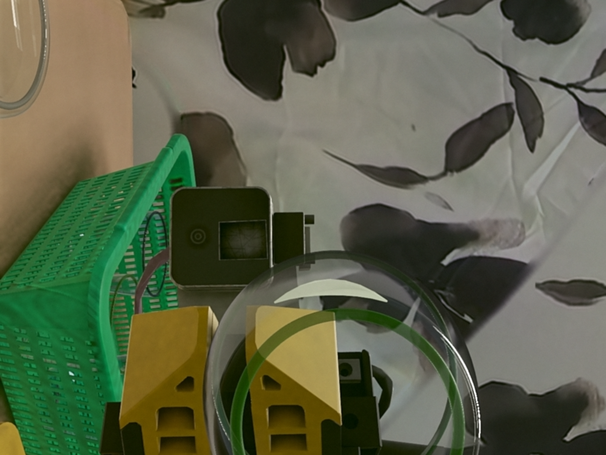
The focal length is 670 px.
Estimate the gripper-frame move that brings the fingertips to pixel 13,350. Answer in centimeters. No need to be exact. The gripper should go 22 centimeters left, 21 centimeters down and 29 centimeters forward.
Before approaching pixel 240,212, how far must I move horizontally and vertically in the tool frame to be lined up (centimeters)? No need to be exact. Go 4 centimeters left and 5 centimeters down.
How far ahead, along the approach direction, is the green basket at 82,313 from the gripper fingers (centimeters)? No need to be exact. Estimated 28 centimeters.
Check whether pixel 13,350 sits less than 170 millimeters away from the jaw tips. no
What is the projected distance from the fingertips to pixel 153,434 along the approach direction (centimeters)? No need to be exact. 7 centimeters from the fingertips.
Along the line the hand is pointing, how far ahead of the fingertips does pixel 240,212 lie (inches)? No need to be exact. Roughly 7 inches ahead of the tips.
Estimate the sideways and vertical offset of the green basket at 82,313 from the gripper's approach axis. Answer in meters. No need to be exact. Move 0.16 meters left and 0.17 meters down.
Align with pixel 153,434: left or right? Left, judging by the image.
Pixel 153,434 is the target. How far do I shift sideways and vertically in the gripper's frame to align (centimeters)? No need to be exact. It's 5 centimeters left and 7 centimeters down.
